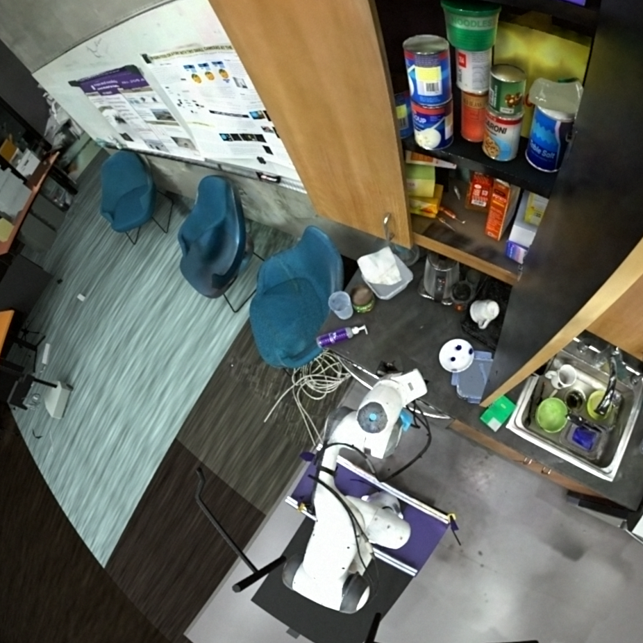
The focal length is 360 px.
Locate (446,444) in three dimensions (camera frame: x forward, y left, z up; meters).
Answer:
(2.010, -0.767, -0.759)

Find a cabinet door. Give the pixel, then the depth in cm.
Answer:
[337, 35], 45.3 cm

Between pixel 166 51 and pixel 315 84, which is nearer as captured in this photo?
pixel 315 84

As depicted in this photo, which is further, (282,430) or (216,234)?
(216,234)

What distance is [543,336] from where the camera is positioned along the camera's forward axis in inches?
14.45

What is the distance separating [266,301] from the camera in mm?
2219

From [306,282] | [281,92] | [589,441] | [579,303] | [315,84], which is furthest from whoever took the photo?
[306,282]

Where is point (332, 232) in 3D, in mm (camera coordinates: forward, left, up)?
(2400, -79, 610)

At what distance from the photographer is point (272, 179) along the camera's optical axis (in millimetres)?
2001

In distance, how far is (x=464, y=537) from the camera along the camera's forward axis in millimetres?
1765

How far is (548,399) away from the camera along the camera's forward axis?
1.240 meters

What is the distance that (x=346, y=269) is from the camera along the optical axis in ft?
8.631

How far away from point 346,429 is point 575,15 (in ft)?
2.892

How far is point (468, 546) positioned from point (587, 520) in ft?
2.650

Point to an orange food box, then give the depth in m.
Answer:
(502, 203), 0.751 m

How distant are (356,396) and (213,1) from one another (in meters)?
2.166

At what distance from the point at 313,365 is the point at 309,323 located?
46.8 centimetres

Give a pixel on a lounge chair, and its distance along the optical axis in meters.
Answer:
(294, 290), 2.175 meters

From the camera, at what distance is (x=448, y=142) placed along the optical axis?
61.5cm

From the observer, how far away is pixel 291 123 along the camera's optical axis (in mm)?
754
